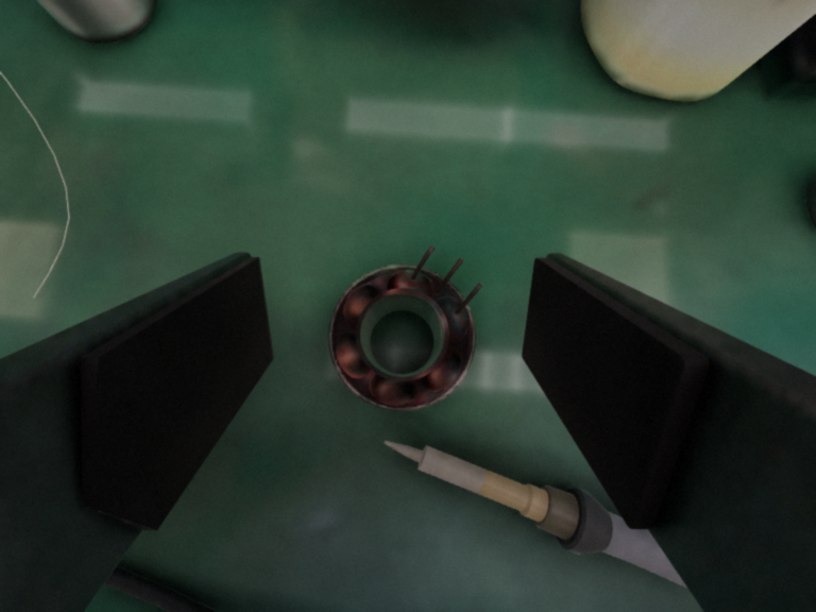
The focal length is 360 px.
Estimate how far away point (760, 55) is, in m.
0.140
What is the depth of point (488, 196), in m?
0.153
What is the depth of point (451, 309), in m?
0.110
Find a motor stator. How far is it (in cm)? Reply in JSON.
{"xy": [411, 291], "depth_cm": 10.7}
